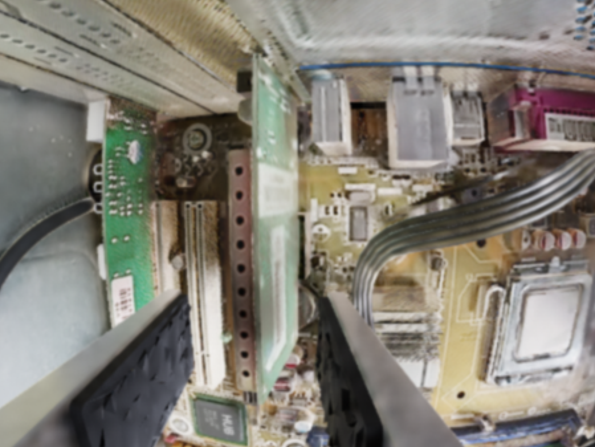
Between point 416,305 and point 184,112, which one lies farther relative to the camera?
point 184,112

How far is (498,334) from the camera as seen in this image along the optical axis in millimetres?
124

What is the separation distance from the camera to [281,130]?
0.328ft

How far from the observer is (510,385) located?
0.13 meters

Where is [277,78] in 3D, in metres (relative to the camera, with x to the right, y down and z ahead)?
(-0.006, -0.043, 0.094)

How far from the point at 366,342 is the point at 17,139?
120mm

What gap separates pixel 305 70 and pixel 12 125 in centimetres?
10.0

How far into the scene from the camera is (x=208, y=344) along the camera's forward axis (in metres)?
0.14

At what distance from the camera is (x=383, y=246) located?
7.4cm

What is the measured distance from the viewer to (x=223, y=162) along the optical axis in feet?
0.47

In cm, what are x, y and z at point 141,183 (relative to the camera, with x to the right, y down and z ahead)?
(-6.2, -1.5, 12.3)

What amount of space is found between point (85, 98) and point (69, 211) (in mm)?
42

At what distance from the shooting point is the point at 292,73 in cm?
10.2

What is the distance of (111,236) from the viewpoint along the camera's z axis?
0.351 ft

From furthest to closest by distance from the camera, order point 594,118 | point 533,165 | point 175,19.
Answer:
point 533,165 > point 594,118 > point 175,19

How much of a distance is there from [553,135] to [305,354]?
0.13 metres
